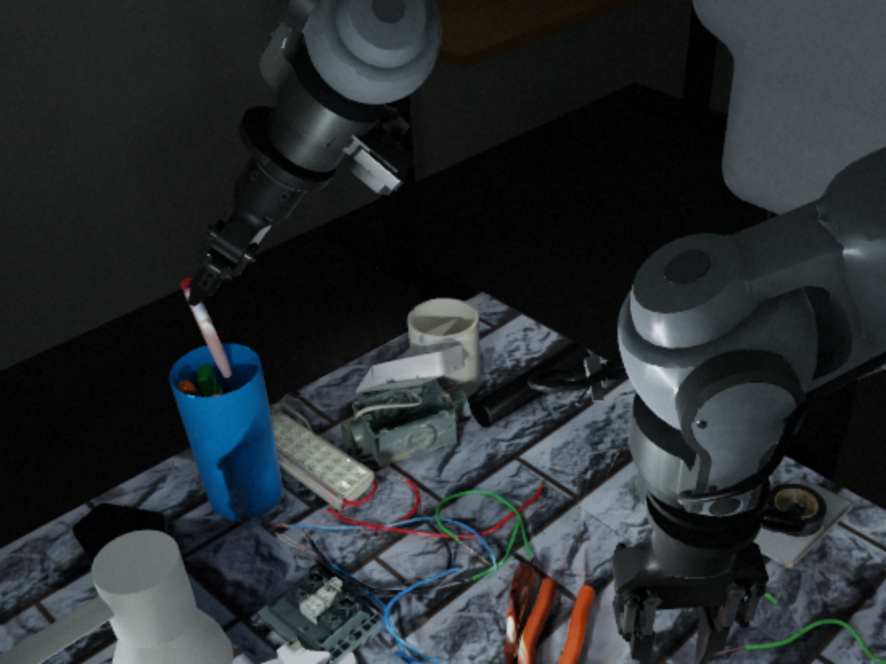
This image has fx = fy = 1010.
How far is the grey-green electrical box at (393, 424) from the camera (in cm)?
109.6
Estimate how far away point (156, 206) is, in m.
2.551
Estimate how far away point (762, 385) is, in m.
0.444
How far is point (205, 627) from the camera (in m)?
0.490
